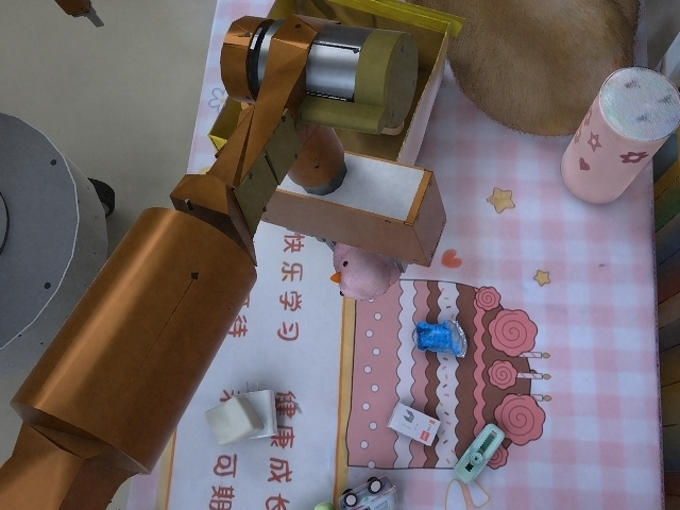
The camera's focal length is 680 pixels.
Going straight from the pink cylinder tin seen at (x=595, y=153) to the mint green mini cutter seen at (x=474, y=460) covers 35.5 cm.
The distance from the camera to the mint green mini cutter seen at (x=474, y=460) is 72.9 cm.
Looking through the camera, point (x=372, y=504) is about 70.1 cm away.
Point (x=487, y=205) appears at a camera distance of 83.6 cm.
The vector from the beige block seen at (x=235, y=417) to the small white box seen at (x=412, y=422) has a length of 19.3 cm.
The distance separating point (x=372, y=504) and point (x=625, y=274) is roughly 39.3 cm.
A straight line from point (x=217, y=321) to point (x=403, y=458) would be 52.9 cm long.
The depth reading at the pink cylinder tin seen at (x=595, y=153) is 73.5 cm.
